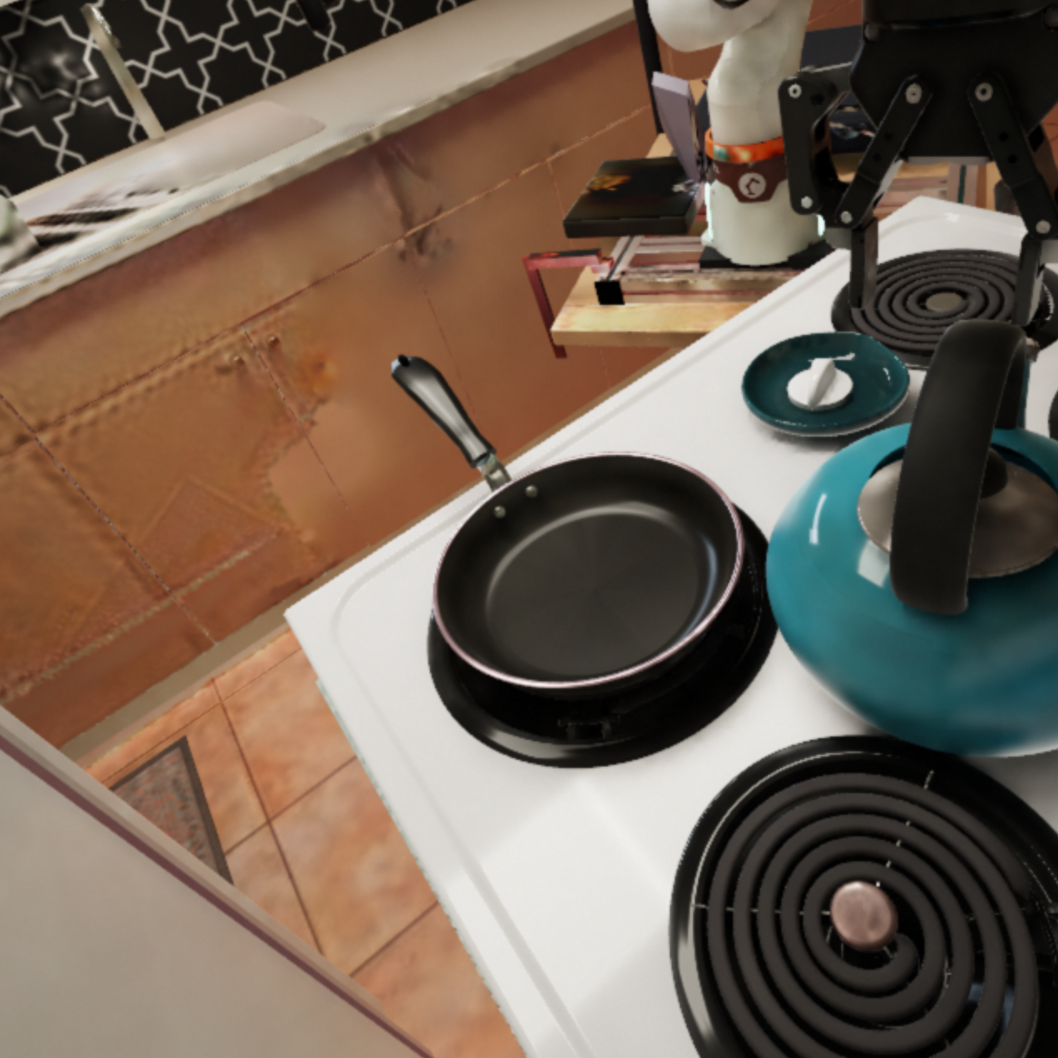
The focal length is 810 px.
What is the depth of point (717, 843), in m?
0.41
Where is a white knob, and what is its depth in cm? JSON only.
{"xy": [818, 389], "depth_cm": 63.6}
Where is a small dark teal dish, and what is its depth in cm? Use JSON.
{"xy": [768, 384], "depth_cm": 68.1}
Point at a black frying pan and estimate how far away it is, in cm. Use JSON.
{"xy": [563, 565], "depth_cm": 57.3}
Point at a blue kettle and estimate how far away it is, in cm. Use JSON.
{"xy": [1017, 667], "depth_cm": 36.5}
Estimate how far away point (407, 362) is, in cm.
66.8
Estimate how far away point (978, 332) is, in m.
0.37
